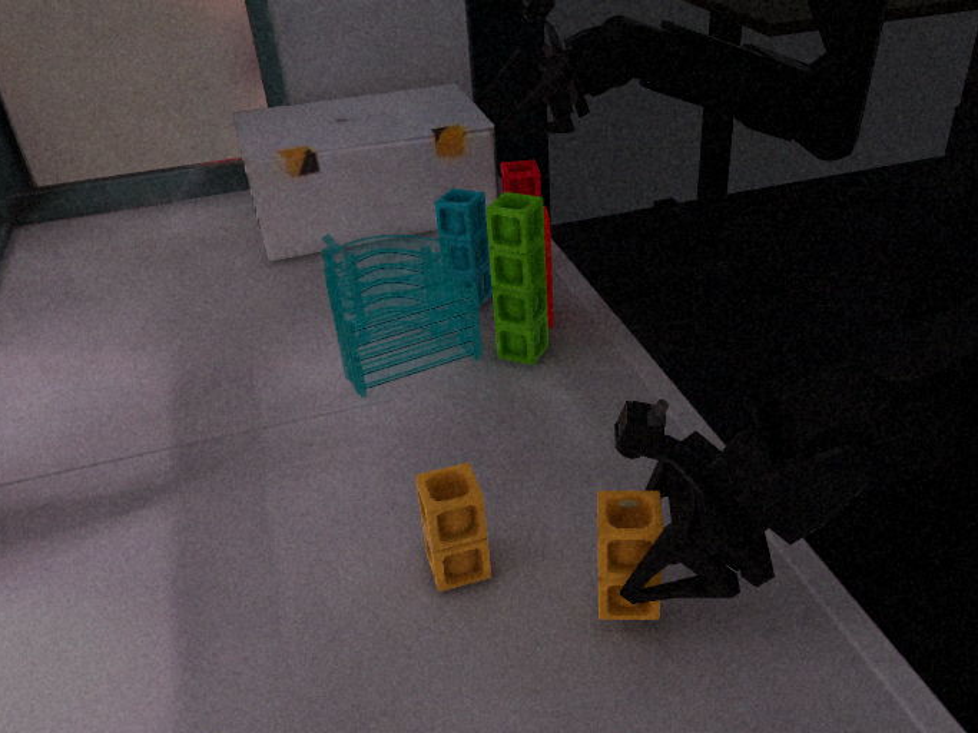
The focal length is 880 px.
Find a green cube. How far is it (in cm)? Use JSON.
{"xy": [516, 211], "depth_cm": 86.1}
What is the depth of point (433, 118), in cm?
123.4
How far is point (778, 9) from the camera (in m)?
2.083
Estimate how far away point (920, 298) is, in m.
1.194
